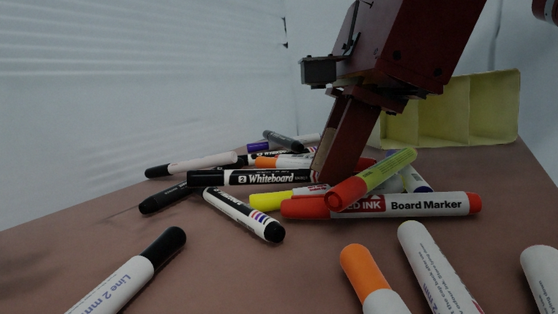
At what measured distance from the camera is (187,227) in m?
0.235

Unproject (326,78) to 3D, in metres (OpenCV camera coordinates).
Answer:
(0.035, -0.058, 0.215)

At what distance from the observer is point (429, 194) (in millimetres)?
199

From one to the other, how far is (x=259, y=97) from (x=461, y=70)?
455mm

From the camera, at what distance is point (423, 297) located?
0.131 meters

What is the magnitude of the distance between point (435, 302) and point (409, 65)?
116 mm

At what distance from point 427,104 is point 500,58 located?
31.2cm

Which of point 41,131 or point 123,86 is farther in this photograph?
point 123,86

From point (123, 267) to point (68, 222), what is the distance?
0.170 meters

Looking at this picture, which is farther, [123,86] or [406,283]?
[123,86]

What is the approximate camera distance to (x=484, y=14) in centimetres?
59.4

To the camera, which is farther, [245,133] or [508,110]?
[245,133]

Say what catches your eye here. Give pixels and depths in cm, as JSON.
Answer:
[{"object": "white marker", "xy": [427, 259], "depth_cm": 13.2}]

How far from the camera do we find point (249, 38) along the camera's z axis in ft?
2.211

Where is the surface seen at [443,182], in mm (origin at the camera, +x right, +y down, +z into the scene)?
(148, 23, 262)

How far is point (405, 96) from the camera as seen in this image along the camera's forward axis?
0.180 meters

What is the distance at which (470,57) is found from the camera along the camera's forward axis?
0.624 metres

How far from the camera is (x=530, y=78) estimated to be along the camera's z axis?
0.583m
